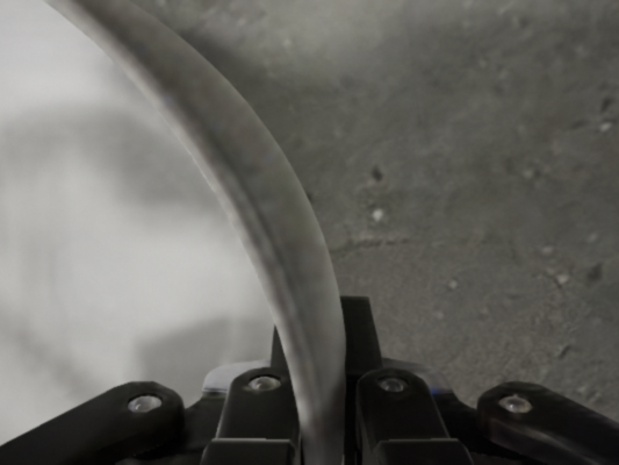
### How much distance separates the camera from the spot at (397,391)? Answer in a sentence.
The depth is 12 cm.

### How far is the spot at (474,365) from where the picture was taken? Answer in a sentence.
It's about 25 cm away.

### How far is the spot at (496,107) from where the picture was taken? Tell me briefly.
Around 22 cm.

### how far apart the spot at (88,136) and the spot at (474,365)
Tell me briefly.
Straight line: 14 cm.

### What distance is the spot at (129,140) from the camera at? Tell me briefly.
About 18 cm.

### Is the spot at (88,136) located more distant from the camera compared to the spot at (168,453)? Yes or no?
Yes

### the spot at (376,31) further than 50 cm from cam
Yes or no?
No

